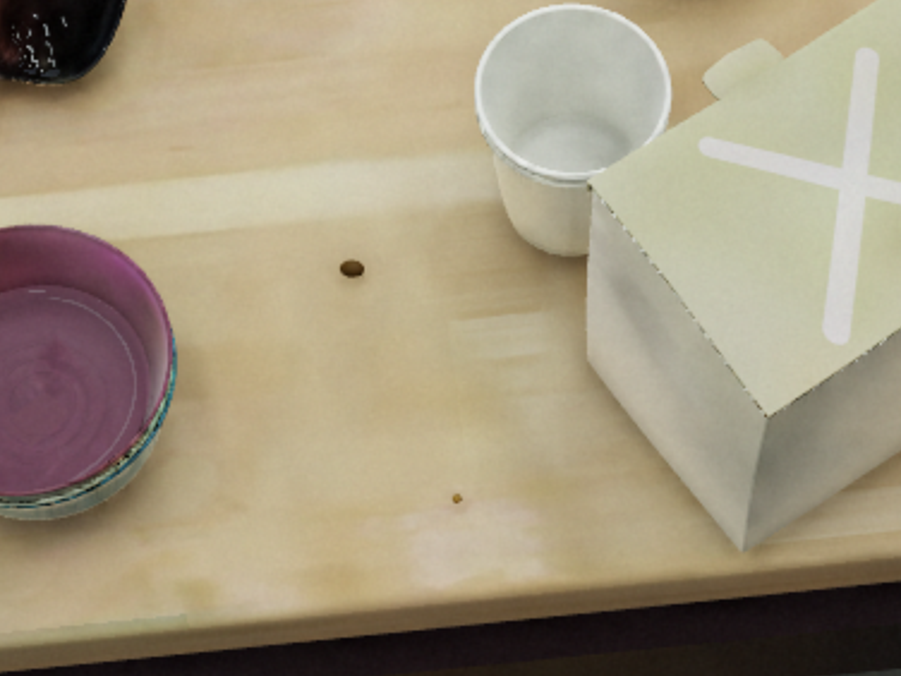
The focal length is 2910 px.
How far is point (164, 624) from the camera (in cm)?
119.3
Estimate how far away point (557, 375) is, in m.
1.224
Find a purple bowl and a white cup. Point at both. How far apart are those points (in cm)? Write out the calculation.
Purple bowl: at (61, 315), depth ≈ 121.2 cm
White cup: at (564, 92), depth ≈ 123.0 cm
Offset in the image plane ≈ 23.1 cm
Depth offset = 123.0 − 121.2 = 1.8 cm
Straight-line distance = √(offset in the image plane² + depth offset²) = √(23.1² + 1.8²) = 23.2 cm
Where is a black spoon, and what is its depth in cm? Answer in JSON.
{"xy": [77, 27], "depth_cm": 128.9}
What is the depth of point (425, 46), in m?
1.284
